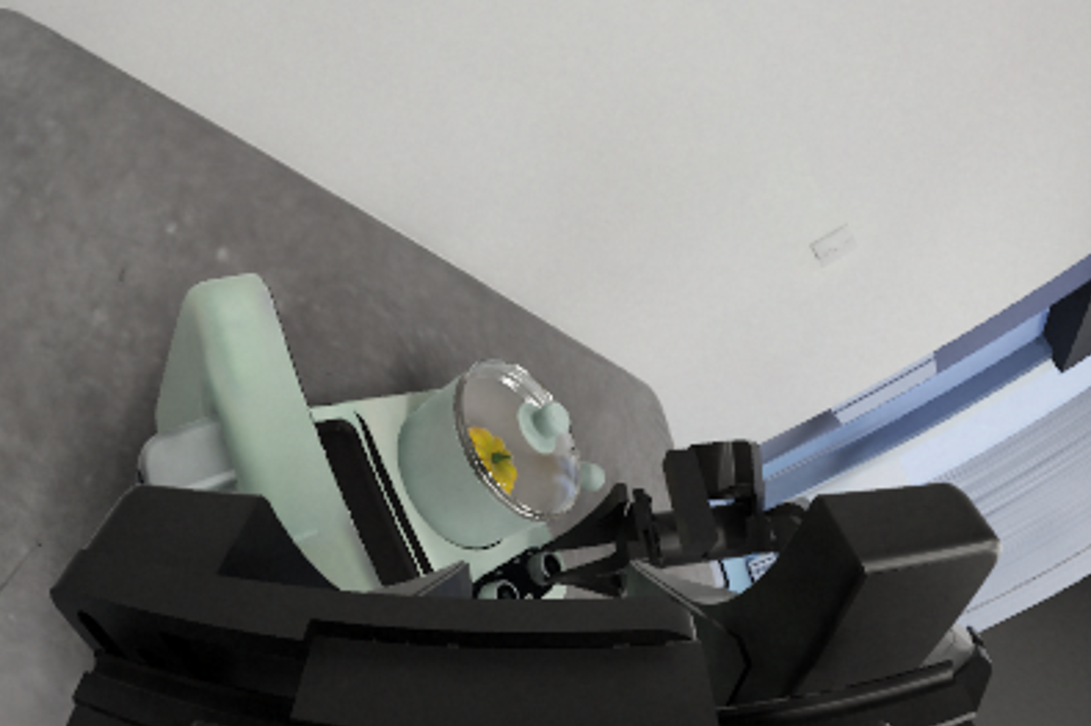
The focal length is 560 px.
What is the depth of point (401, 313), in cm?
67.5
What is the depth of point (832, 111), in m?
0.710
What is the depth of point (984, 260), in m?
1.118
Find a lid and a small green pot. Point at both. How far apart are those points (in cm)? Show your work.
Lid: pixel (493, 390), depth ≈ 48.0 cm
Small green pot: pixel (451, 514), depth ≈ 46.3 cm
Offset in the image plane ≈ 11.2 cm
Depth offset = 48.0 − 46.3 = 1.7 cm
Total distance = √(offset in the image plane² + depth offset²) = √(11.2² + 1.7²) = 11.3 cm
